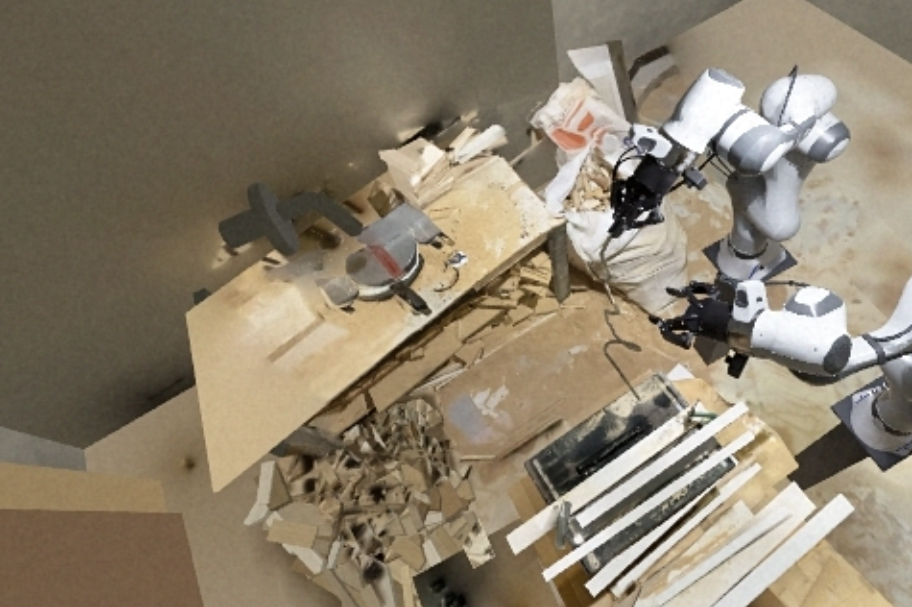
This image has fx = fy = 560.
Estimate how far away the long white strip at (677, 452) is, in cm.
157.5
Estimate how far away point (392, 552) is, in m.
2.040
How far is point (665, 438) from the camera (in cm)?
159.1
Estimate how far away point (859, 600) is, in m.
1.544
